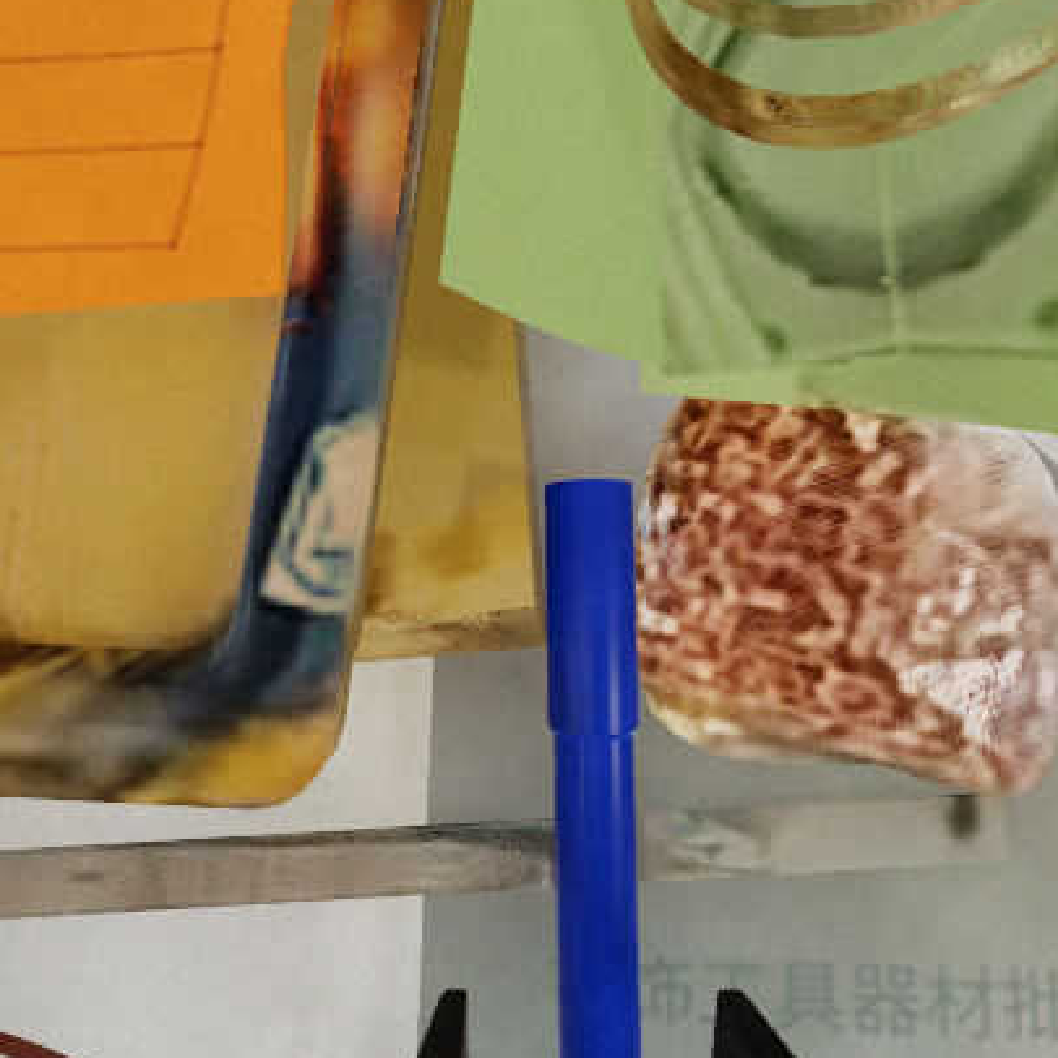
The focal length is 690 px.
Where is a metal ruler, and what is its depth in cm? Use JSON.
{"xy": [56, 869], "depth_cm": 10.7}
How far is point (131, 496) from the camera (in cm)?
5.9
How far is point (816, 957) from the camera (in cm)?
10.7
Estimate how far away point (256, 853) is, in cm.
10.7
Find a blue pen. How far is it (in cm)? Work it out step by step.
Location: (585, 960)
Edge pixels: (555, 837), (635, 835)
Span in pixels = sqrt((635 - 555)^2 + (837 - 835)^2) = 80 px
Real span ≈ 1.1 cm
Distance = focal length * real span / span in pixels = 690 * 1.1 / 80 = 9.5 cm
